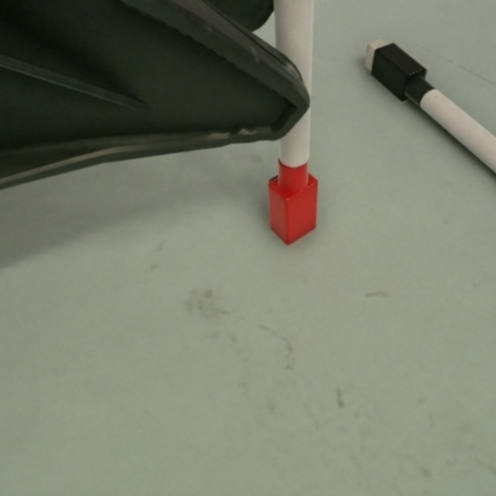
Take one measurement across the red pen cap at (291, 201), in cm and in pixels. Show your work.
Physical size ≈ 1.7 cm
Edges: (268, 200), (317, 203)
Size in pixels = sqrt((317 - 268)^2 + (203 - 200)^2) = 49 px
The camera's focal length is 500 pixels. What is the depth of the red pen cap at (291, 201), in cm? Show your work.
Distance from the camera = focal length * physical size / size in pixels = 500 * 1.7 / 49 = 17.3 cm
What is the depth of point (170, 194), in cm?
19.6
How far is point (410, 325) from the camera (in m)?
0.153
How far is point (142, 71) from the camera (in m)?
0.096
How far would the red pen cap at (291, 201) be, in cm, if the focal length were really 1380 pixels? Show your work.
Distance from the camera = focal length * physical size / size in pixels = 1380 * 1.7 / 49 = 47.9 cm
